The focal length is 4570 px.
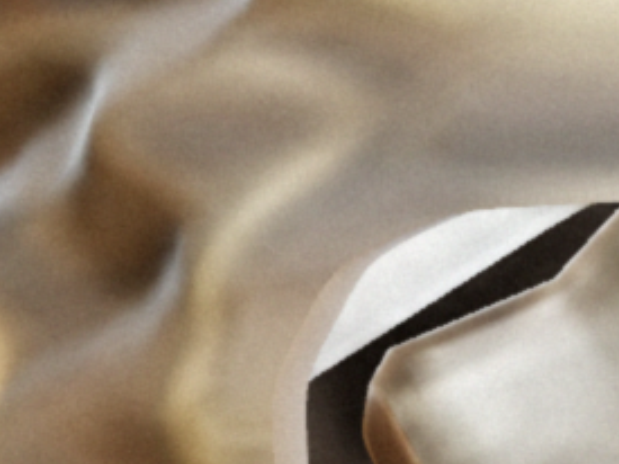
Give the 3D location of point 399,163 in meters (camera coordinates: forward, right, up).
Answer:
(0.468, 0.009, 0.007)

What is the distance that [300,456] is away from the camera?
458mm

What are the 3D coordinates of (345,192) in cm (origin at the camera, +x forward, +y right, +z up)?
(46.5, 0.4, 0.4)

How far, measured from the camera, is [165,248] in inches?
18.47

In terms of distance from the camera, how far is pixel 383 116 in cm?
47.3

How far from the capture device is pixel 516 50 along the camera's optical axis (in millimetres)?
477

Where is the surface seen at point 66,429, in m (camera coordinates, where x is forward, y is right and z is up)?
(0.459, -0.024, -0.020)

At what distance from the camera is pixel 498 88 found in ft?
1.554

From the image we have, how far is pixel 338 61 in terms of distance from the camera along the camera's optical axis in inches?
18.66

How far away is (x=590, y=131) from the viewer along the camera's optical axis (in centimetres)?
48.0

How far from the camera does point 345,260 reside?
460mm

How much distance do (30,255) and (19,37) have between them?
0.030m

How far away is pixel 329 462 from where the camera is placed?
0.535 m

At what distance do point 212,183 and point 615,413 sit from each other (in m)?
0.065
